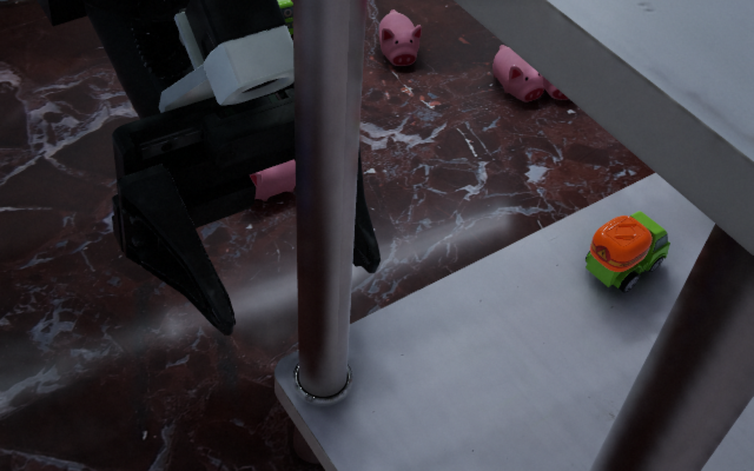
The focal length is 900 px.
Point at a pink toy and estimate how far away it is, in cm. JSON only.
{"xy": [398, 46], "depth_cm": 70.3}
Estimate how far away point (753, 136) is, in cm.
14.7
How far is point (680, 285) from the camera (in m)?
0.499
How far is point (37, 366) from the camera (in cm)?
51.4
